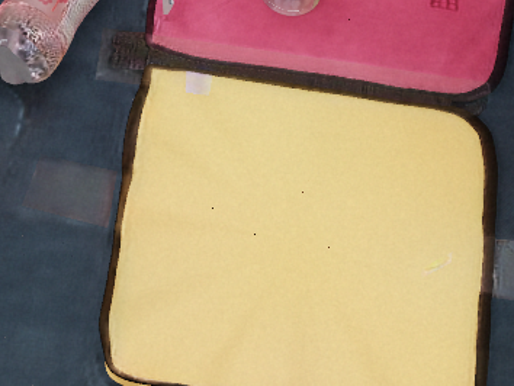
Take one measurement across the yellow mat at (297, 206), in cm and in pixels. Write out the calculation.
Physical span ≈ 29.7 cm
Opposite edges: (117, 206), (496, 206)
Span in pixels = 496 - 117 = 379 px
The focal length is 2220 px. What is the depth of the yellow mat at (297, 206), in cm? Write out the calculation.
Depth = focal length × physical span / span in pixels = 2220 × 29.7 / 379 = 174.0 cm
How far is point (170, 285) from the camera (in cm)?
167.5
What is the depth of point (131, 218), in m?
1.701
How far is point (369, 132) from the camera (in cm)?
177.6
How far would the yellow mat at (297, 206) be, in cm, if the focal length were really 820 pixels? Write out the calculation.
Depth = focal length × physical span / span in pixels = 820 × 29.7 / 379 = 64.3 cm
